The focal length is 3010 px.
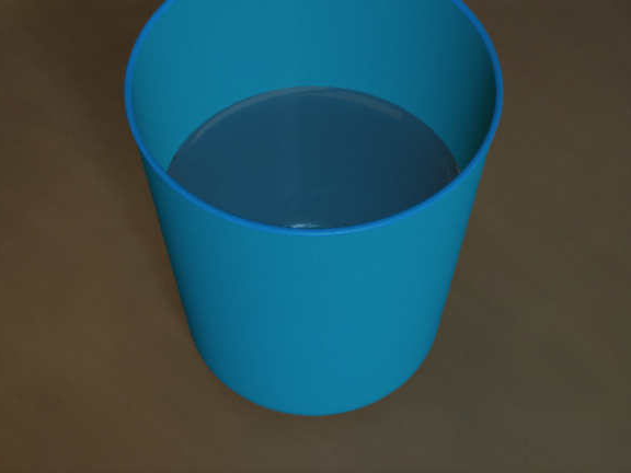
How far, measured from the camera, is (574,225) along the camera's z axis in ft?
2.28

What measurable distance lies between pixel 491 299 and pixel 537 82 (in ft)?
0.22

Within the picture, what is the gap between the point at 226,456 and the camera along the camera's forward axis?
656mm

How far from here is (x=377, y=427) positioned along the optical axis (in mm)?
661

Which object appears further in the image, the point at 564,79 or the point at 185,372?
the point at 564,79

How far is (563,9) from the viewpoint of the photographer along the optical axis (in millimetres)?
737

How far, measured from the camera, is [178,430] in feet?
2.17

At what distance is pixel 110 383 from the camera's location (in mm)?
668

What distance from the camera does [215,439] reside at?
0.66 meters

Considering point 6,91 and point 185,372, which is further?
point 6,91

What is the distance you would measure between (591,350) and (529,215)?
0.133 ft

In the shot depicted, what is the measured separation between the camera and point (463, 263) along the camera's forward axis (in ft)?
2.26

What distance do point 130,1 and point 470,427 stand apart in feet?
0.49

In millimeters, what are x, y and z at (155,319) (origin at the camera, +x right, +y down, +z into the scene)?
(-36, 19, 679)

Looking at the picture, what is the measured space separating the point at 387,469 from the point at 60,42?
0.15m

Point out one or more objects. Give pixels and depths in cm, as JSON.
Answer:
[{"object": "blue plastic cup", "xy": [265, 139], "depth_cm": 65.4}]

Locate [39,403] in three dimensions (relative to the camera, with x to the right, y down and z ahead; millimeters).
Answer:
(-61, 37, 665)
